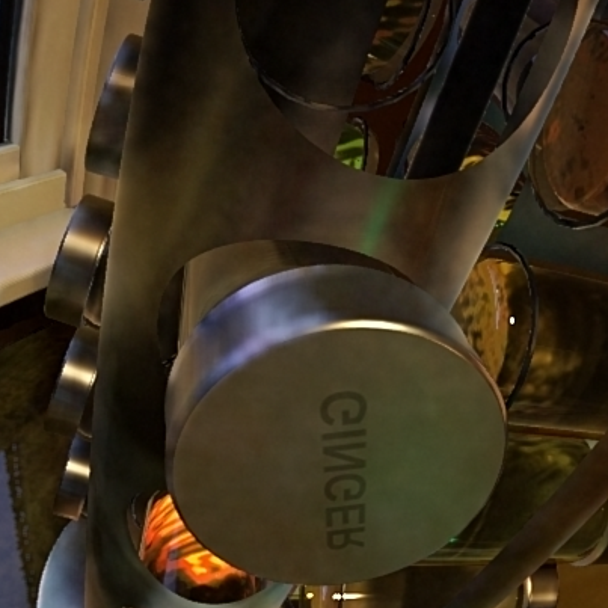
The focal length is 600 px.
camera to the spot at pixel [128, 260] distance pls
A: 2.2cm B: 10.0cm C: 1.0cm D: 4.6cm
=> B
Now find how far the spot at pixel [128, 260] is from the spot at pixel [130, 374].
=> 2.2cm.
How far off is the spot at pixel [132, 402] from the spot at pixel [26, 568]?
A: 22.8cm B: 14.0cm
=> A
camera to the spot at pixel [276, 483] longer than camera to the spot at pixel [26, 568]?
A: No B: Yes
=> A
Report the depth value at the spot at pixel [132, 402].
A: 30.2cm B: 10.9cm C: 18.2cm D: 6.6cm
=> B
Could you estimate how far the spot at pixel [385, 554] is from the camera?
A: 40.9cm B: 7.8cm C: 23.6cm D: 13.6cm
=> B
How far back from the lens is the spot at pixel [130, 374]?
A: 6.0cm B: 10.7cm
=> B
